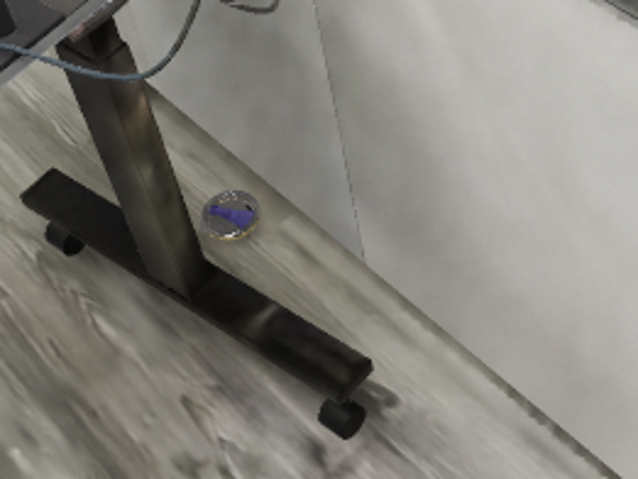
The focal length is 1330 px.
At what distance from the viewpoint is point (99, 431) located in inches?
71.39

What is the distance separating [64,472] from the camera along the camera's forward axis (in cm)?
178.1

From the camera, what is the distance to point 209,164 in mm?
2086

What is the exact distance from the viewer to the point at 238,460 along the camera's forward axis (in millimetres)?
1754

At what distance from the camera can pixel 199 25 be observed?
5.672ft

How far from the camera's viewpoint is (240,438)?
177.3 cm

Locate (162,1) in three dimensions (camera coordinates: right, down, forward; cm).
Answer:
(-20.9, -31.9, 178.2)

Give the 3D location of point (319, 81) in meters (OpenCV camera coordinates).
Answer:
(0.000, -0.182, 1.532)

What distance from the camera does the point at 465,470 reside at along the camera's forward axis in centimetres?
169.5

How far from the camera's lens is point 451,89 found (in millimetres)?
1290

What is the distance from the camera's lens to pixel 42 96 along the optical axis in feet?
7.336
